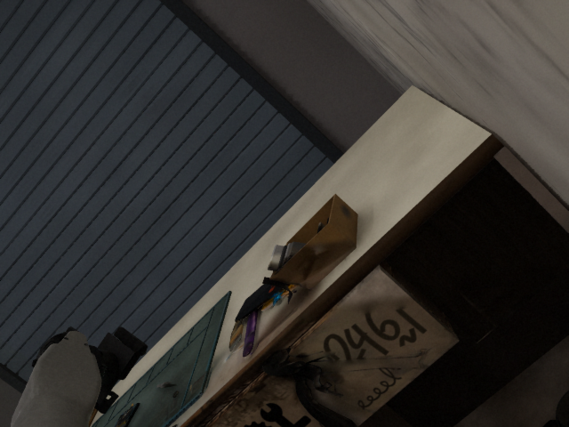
[request] between the spot at pixel column 115, row 265 and the black flat slab near column 252, row 302 which is further from camera
[reply] The spot at pixel column 115, row 265.
[request] How much farther than the purple stick near column 250, row 324 is the spot at pixel column 110, row 71 from the camera?
[reply] Around 1.69m.
[request] Work out how far the brown box near column 319, row 262 is from the camera's viewpoint.
[reply] Around 0.84m.
[request] Would you say the spot at pixel column 380, row 104 sits under 1.7m away from the camera? True or false?
[reply] False.
[request] The brown box near column 319, row 262 from the black flat slab near column 252, row 302, distance?
[reply] Around 0.20m.
[request] Can you tell how far the spot at pixel column 311, row 87 is from the camera?
[reply] Around 2.65m.
